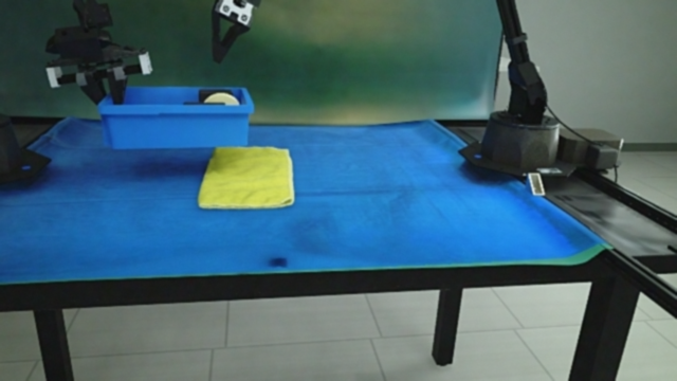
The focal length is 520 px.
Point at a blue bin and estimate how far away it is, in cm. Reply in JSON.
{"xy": [193, 123], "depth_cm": 83.6}
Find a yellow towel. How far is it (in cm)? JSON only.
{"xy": [249, 181], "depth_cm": 86.7}
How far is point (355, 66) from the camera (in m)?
1.28
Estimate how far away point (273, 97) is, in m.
1.27
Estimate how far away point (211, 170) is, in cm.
91.4
